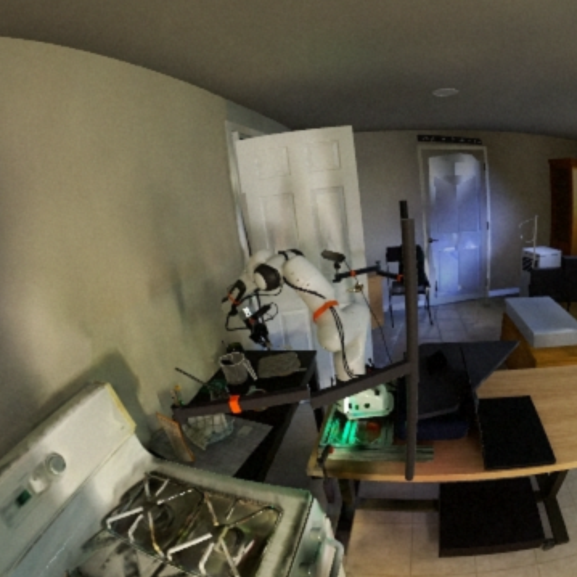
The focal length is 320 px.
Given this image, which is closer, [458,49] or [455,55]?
[458,49]

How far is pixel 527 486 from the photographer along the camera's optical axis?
39.92 inches

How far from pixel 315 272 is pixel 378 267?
60.9cm

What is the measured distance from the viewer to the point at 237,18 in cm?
89.3

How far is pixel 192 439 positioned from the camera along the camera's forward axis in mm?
1132

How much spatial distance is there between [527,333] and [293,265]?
1918 millimetres

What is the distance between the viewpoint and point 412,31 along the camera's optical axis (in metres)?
1.024

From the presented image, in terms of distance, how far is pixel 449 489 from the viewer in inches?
46.56

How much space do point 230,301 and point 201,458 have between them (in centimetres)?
68.0

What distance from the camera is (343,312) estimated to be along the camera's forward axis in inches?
40.73

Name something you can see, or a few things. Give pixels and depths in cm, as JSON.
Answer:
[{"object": "translucent jug", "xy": [240, 365], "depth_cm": 148.1}, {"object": "grey pot holder", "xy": [274, 364], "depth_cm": 161.9}, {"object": "laptop", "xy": [508, 428], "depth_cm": 84.8}]

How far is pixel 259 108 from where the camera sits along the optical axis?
2.190 meters

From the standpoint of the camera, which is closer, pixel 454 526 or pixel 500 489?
pixel 454 526

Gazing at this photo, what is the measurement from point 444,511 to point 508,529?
0.319 metres

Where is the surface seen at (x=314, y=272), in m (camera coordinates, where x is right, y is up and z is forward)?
(0.086, 0.054, 1.079)

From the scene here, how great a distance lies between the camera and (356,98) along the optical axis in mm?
2147

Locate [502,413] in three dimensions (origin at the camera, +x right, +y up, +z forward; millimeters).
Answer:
(770, -459, 924)

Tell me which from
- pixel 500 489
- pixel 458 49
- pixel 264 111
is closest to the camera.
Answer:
pixel 500 489
